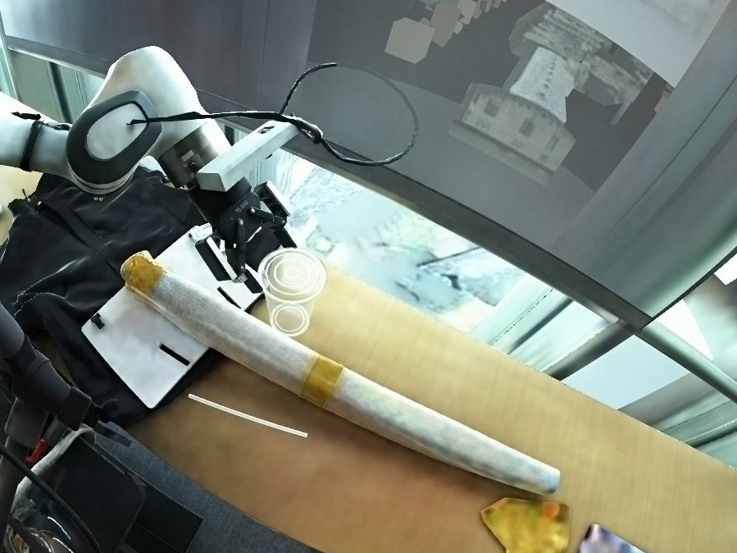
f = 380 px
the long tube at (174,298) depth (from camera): 52.2 cm.
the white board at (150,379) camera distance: 49.9 cm.
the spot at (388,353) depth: 63.8 cm.
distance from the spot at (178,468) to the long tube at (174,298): 25.8 cm.
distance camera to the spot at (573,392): 67.1 cm.
